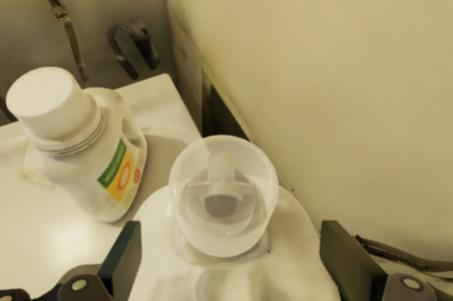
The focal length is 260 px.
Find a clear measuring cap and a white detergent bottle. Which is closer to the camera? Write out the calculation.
Clear measuring cap: pixel (244, 192), depth ≈ 14.1 cm
White detergent bottle: pixel (105, 192), depth ≈ 31.8 cm
Compare the depths: 14.1 < 31.8
Closer to the camera: clear measuring cap
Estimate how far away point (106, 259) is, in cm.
9.4
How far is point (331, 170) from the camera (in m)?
0.327
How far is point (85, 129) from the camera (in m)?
0.249
